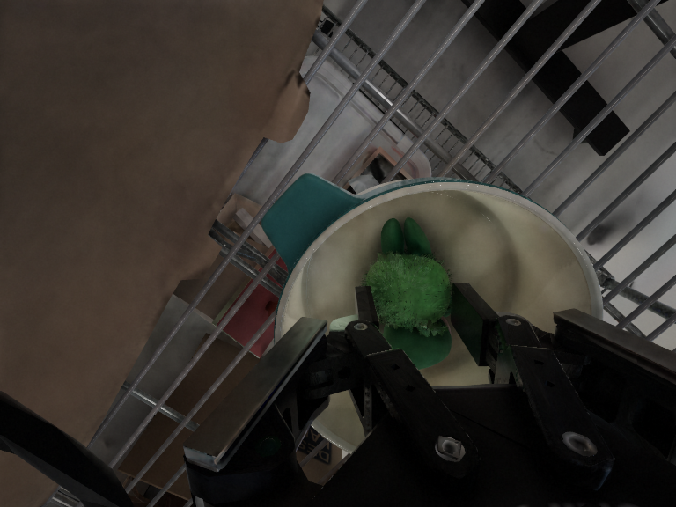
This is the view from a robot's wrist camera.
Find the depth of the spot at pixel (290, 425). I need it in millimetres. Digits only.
100
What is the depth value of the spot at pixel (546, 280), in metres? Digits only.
0.154
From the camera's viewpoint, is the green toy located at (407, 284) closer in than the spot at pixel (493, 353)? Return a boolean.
False
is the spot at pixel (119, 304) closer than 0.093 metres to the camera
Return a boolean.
False
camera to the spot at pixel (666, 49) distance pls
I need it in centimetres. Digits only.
15.4
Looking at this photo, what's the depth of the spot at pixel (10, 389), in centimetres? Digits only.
15.3
